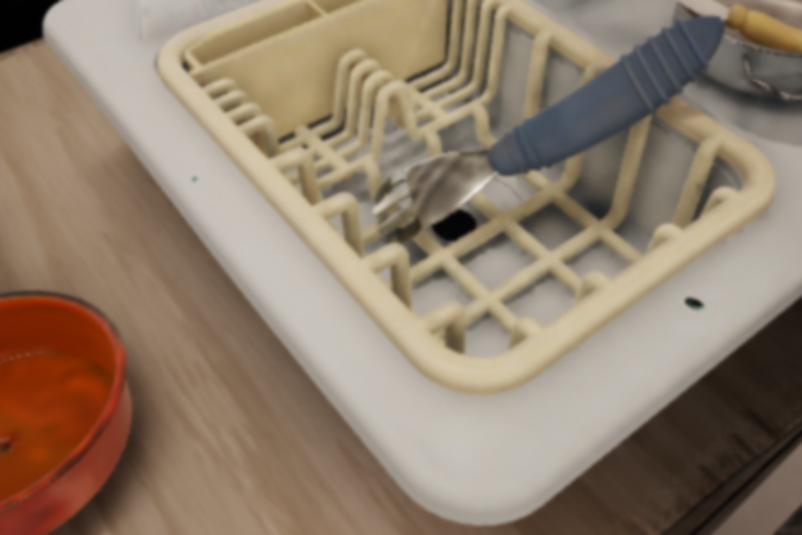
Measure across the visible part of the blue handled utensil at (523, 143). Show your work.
Physical size ≈ 12.6 cm
Edges: (389, 217), (721, 36)
Apparent size = √((721 - 389)² + (217 - 36)²) = 378 px
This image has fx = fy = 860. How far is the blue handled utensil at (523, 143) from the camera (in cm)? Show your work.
Distance from the camera = focal length · physical size / apparent size = 860 · 12.6 / 378 = 28.7 cm
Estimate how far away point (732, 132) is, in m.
0.275
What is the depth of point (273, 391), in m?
0.311
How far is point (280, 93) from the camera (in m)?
0.326
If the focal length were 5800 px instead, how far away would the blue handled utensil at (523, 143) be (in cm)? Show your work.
Distance from the camera = focal length · physical size / apparent size = 5800 · 12.6 / 378 = 193.3 cm
